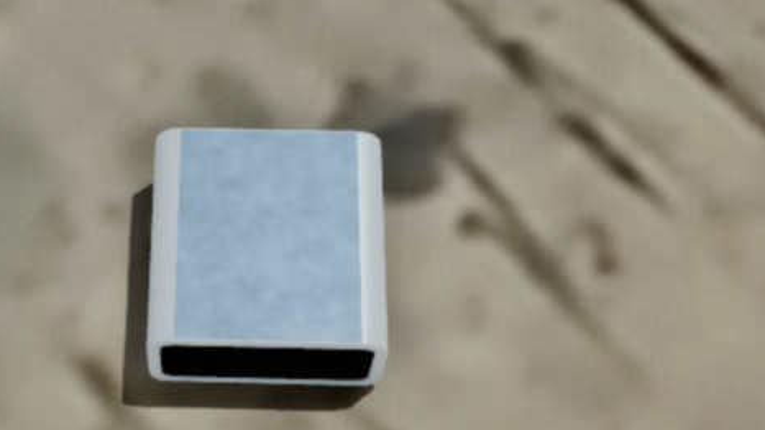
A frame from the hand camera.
The breadth of the tube offcut near <266, 283> is about 2.9cm.
